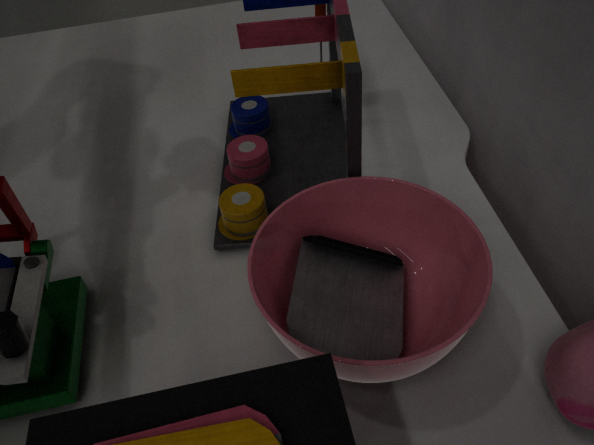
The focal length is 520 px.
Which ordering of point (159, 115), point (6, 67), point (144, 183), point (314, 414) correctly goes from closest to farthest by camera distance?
point (314, 414)
point (144, 183)
point (159, 115)
point (6, 67)

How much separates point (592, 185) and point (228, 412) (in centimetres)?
28.5

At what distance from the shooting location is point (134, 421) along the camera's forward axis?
0.647ft

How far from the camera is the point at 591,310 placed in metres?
0.372

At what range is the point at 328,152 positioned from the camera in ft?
1.645

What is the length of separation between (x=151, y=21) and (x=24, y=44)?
0.183 metres

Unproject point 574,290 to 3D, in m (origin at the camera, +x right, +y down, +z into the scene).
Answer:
(0.207, 0.051, 0.388)

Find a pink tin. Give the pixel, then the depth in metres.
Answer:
[249,154], 0.465 metres

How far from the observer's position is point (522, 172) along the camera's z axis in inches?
17.12

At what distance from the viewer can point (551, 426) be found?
0.314 m

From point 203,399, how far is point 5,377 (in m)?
0.136

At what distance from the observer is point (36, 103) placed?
2.059 feet

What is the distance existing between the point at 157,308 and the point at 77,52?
0.473 meters

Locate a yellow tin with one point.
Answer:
(246,206)

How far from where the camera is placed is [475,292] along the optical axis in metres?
0.323

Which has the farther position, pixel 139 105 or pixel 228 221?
pixel 139 105

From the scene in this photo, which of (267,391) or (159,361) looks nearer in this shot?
(267,391)

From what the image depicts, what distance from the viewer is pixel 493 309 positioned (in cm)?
37.4

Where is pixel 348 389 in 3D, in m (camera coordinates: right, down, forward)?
(0.034, 0.110, 0.342)
